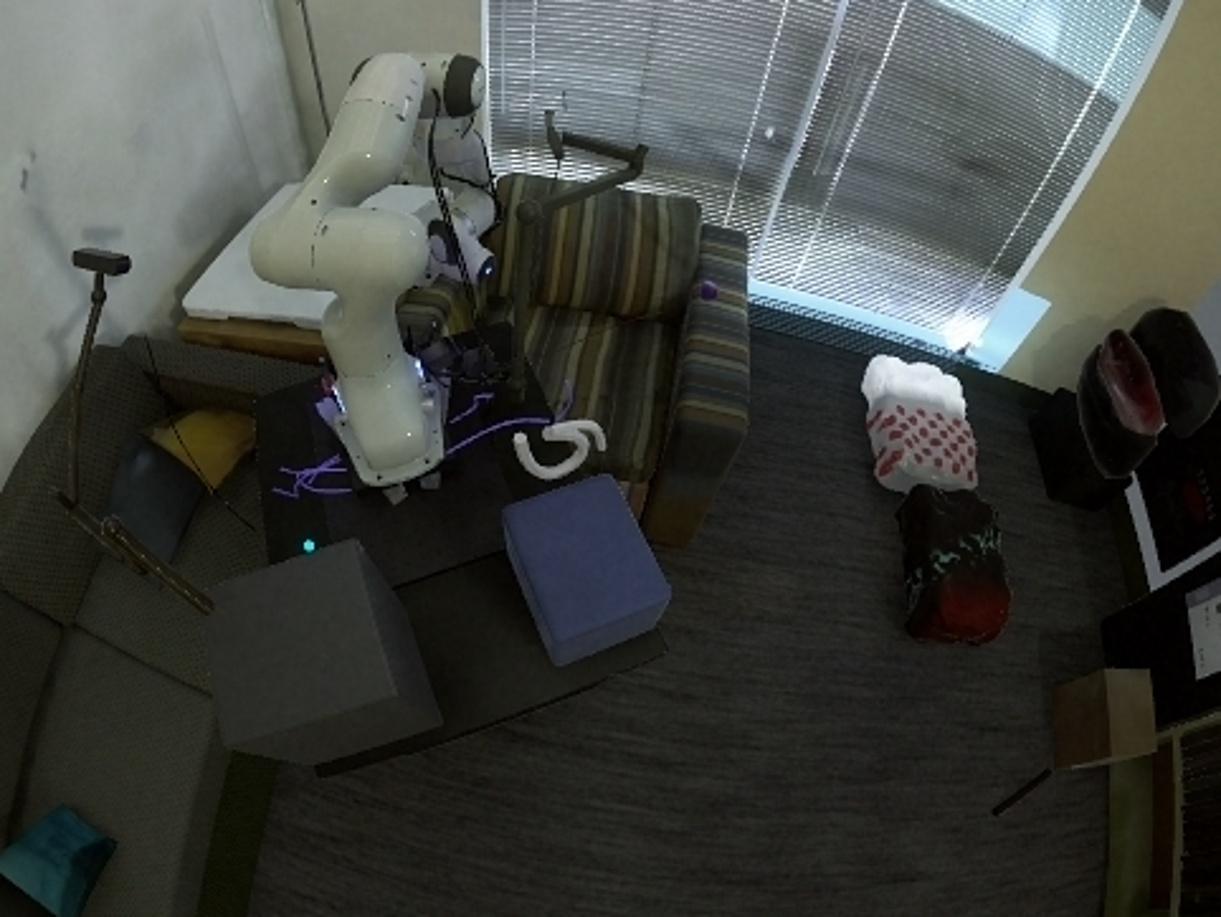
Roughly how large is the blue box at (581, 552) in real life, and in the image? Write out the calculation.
Actual span ≈ 23.1 cm
Opposite edges: (556, 489), (617, 643)
Apparent span = √((617 − 556)² + (643 − 489)²) = 166 px
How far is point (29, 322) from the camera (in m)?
0.81
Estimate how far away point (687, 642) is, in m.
1.57
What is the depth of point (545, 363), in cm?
146.6
